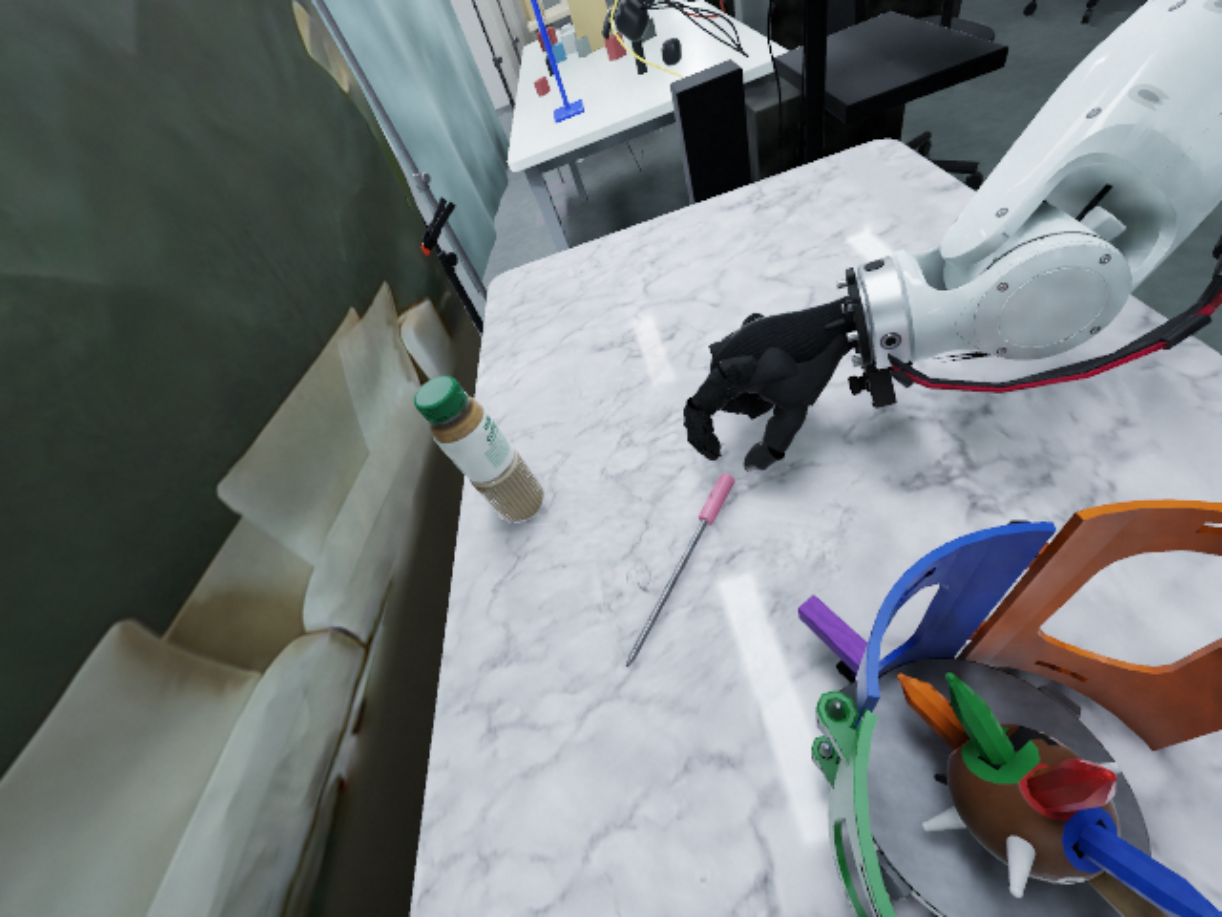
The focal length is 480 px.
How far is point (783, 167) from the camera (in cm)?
117.5
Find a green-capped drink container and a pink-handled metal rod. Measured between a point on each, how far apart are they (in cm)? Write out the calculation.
Green-capped drink container: pixel (468, 425), depth ≈ 40.4 cm
Pink-handled metal rod: pixel (705, 512), depth ≈ 42.9 cm
Difference across the image ≈ 21.7 cm
Depth difference = 42.9 − 40.4 = 2.5 cm
Total distance = √(difference across the image² + depth difference²) = √(21.7² + 2.5²) = 21.8 cm
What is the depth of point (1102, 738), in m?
0.277
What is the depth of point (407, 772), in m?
0.636
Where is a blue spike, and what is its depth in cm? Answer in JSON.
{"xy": [1137, 879], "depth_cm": 17.5}
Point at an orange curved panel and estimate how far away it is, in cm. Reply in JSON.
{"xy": [1077, 554], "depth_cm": 20.1}
